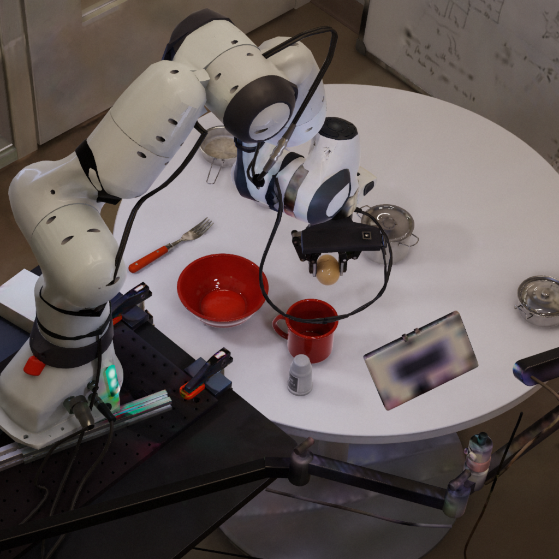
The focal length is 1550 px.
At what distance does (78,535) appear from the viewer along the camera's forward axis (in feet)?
7.686

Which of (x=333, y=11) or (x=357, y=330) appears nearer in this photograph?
(x=357, y=330)

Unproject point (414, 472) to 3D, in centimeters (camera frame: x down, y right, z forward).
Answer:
(42.9, 29.9, 344.8)

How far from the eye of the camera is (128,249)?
2.901 m

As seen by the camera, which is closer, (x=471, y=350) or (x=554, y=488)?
(x=471, y=350)

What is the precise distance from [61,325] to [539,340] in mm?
928

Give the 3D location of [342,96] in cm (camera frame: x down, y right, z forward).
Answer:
(-38.0, 13.1, 321.7)

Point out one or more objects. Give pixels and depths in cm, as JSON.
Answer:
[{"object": "domed steel lid", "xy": [547, 293], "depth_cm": 279.0}, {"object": "red bowl", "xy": [225, 290], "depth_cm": 283.4}, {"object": "low steel pot", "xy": [534, 318], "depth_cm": 278.8}, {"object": "red handled fork", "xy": [194, 236], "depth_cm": 292.6}, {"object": "grey shaker", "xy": [304, 382], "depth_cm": 265.7}, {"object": "brown egg", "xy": [324, 275], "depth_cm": 276.0}]

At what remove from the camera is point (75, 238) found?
214.9 cm

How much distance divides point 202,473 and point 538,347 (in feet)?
2.302

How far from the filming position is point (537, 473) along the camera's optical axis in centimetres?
348.6

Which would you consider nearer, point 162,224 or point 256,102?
point 256,102

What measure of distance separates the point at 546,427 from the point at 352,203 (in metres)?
0.646

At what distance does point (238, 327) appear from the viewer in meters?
2.780

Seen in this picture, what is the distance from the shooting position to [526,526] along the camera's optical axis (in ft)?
11.114

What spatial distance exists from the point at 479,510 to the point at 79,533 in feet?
4.282

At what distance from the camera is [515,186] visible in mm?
3050

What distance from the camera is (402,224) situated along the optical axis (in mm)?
2875
